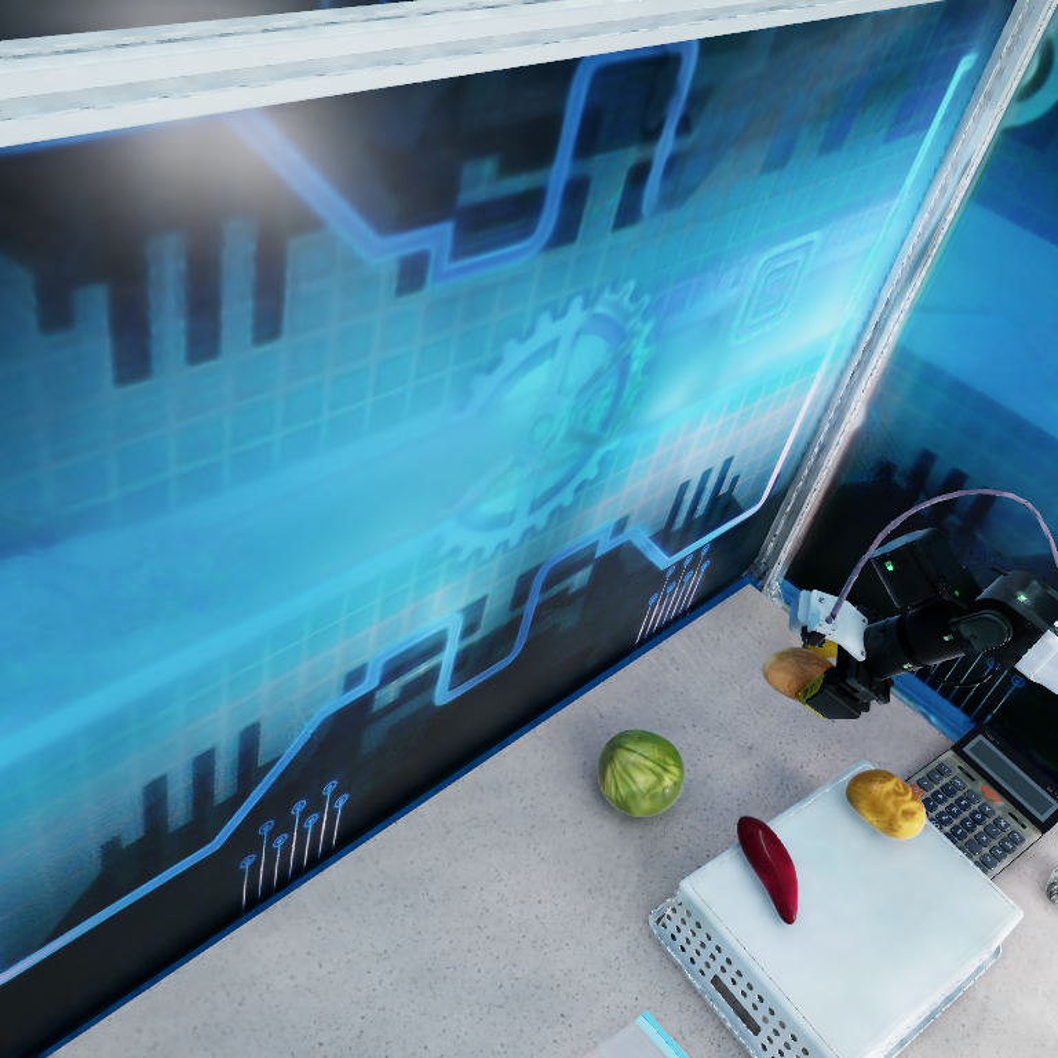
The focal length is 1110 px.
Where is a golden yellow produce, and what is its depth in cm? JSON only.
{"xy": [901, 807], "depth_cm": 118.3}
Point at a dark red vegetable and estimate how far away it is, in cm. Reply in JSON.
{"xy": [773, 871], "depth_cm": 111.9}
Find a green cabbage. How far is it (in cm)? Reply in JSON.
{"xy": [638, 773], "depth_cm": 122.7}
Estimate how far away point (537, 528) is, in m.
1.065
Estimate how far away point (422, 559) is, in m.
0.944
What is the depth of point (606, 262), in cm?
87.2
